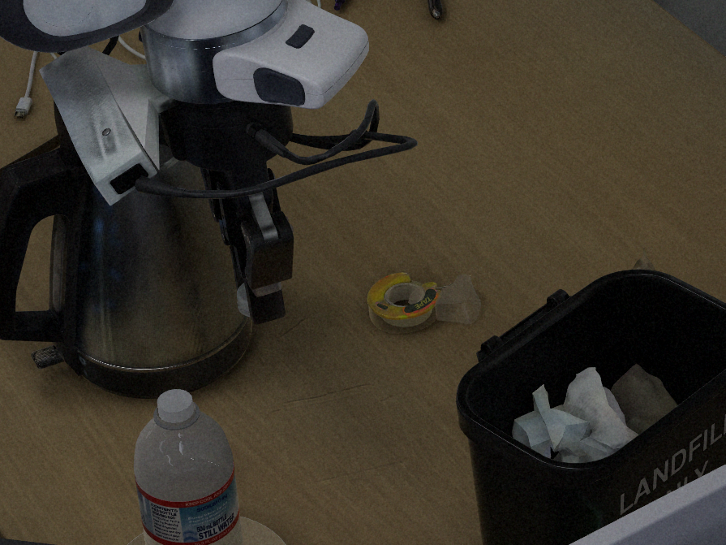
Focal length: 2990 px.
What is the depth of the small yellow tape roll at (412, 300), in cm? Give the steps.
Actual size ≈ 8.0 cm
Endpoints: (369, 307), (475, 292)
Size in pixels = √((475 - 369)² + (307 - 292)²) = 107 px
Depth = focal length · actual size / size in pixels = 2990 · 8.0 / 107 = 223.6 cm
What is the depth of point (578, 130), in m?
2.382
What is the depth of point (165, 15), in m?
1.725
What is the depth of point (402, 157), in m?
2.371
